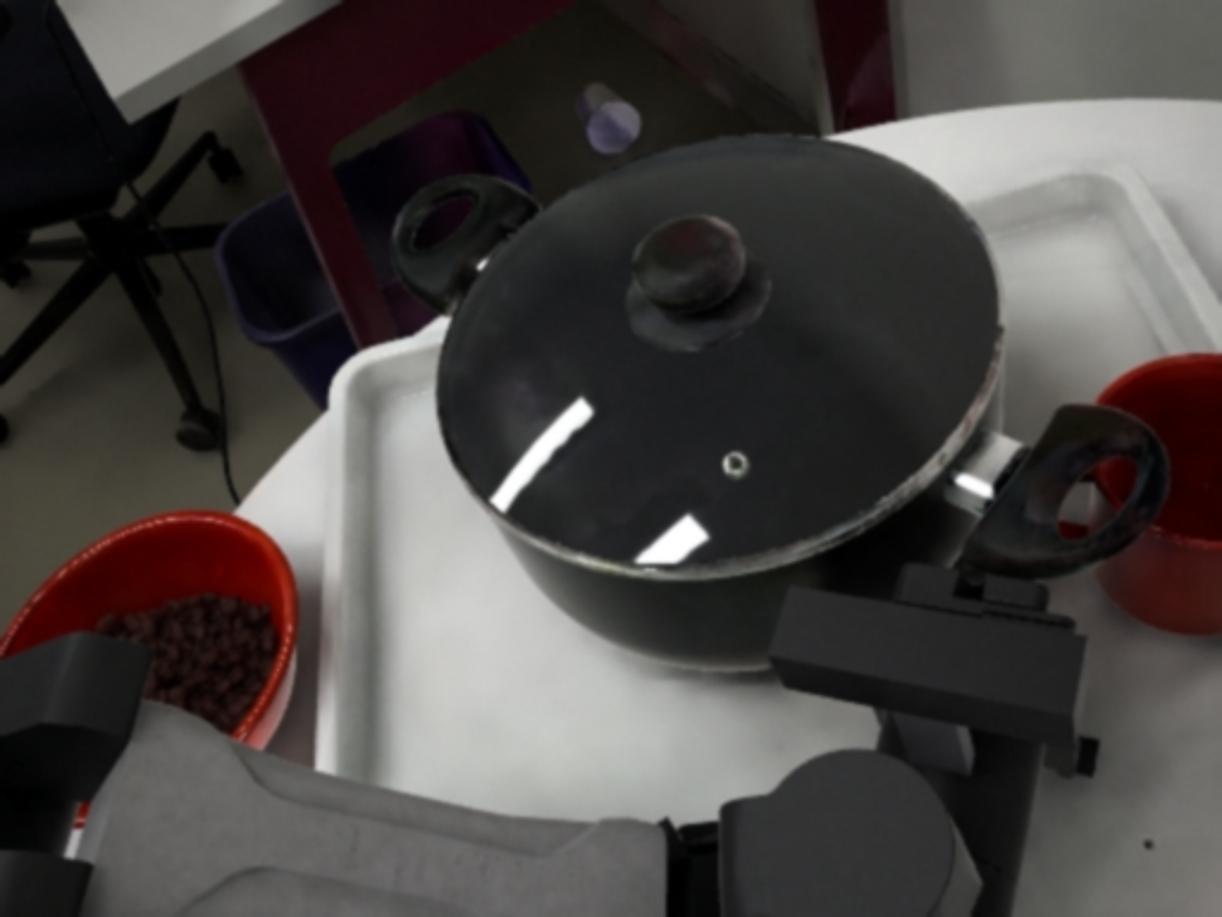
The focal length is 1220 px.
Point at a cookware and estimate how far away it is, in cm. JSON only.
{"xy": [710, 380], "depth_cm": 48.0}
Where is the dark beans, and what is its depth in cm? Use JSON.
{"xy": [247, 617], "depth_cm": 61.9}
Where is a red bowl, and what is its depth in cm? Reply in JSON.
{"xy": [139, 567], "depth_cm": 62.8}
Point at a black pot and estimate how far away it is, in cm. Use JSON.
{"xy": [984, 495], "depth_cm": 45.4}
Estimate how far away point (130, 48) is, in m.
1.055
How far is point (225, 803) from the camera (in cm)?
34.7
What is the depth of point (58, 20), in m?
1.698
